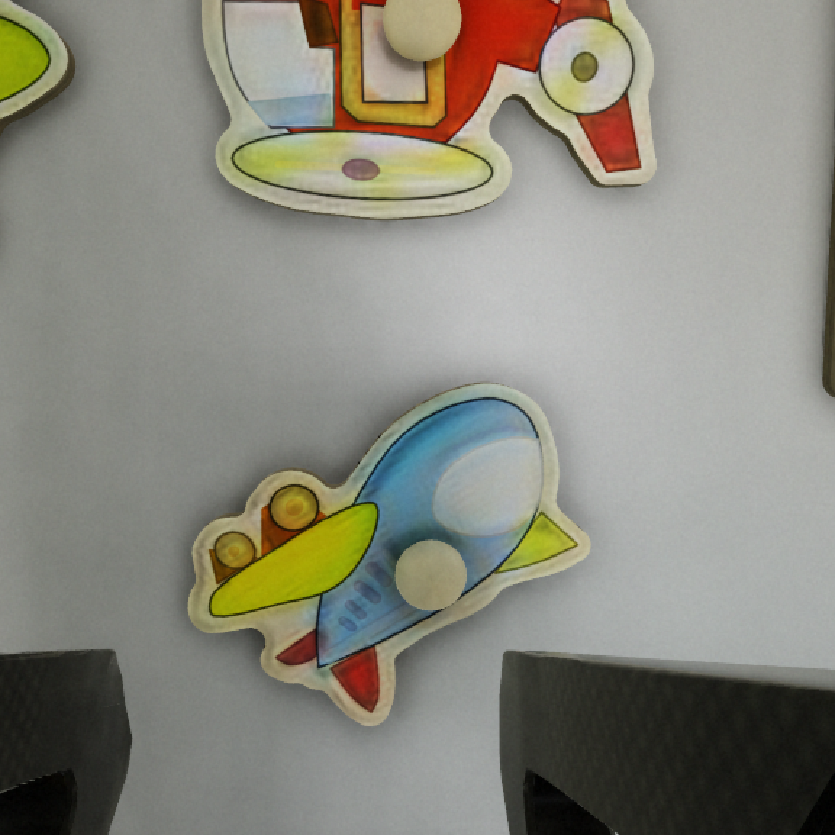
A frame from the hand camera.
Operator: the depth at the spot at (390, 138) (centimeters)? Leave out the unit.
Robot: 13.5
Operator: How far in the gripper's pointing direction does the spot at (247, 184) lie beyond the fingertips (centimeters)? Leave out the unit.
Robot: 6.3
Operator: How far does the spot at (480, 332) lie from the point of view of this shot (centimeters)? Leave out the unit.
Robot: 14.3
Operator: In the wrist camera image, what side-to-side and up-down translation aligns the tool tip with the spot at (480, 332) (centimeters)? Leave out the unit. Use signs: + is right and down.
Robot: +2.6, -4.1
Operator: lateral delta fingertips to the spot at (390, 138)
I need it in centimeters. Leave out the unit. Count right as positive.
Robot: +0.9
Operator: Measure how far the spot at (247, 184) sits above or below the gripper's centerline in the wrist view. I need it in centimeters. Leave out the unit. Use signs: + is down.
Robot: -6.8
